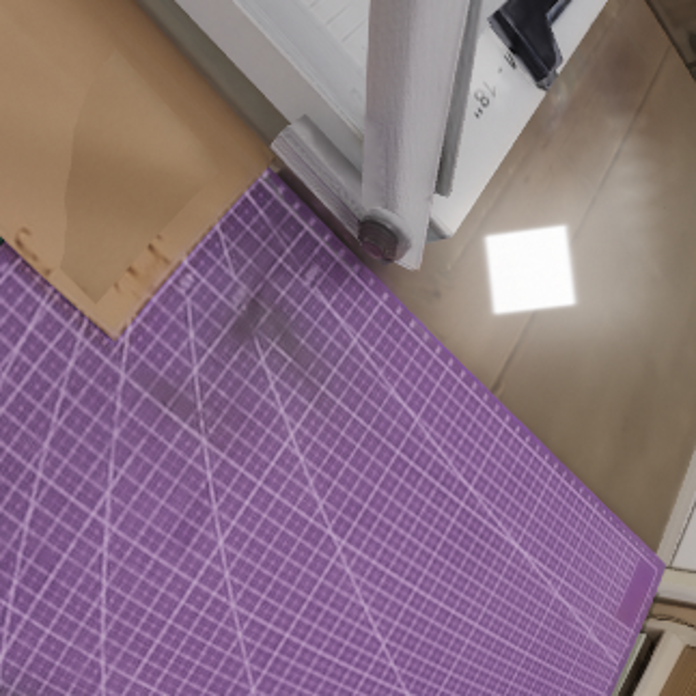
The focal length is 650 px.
Between the brown cardboard rectangle at (115,182) and the black paper guide at (518,14), what's the distance? I need it in m. ~0.210 metres
Tell me the distance between the spot at pixel (352,460) and the spot at pixel (386,54). I need it in m. Around 0.175 metres.
is the spot at pixel (289,520) more distant from the lens than the brown cardboard rectangle at (115,182) yes
Say whether the black paper guide at (518,14) is located less than 0.4 metres from the camera that shot this. yes
Give an estimate of the distance between the spot at pixel (233,307) and the spot at pixel (358,578). I need it in m. About 0.135 metres apart.
Say whether the spot at pixel (358,578) sits closer to the lens than the spot at pixel (386,54) does. no
In the actual world, the spot at pixel (289,520) is how far from the spot at pixel (516,477)? I need it in m. Somewhere around 0.136 metres.
Could you check if the spot at pixel (1,151) is closer to the camera than 0.4 metres? yes
